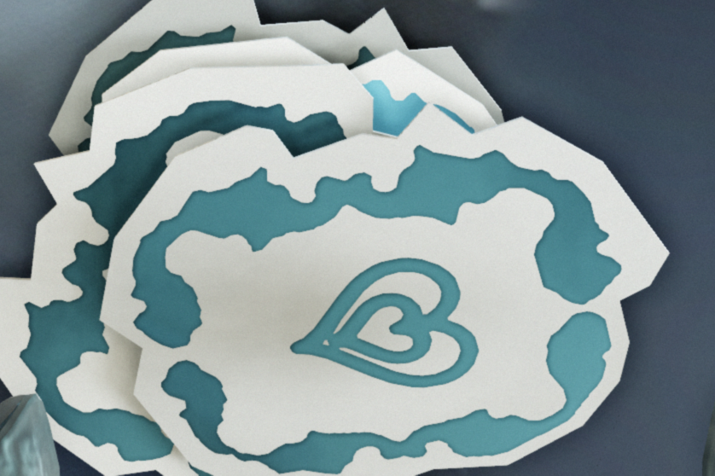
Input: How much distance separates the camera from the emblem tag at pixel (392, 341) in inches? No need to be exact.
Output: About 4 in
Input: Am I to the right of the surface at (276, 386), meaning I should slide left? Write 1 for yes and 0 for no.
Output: 1
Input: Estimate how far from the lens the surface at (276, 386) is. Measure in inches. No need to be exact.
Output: About 4 in
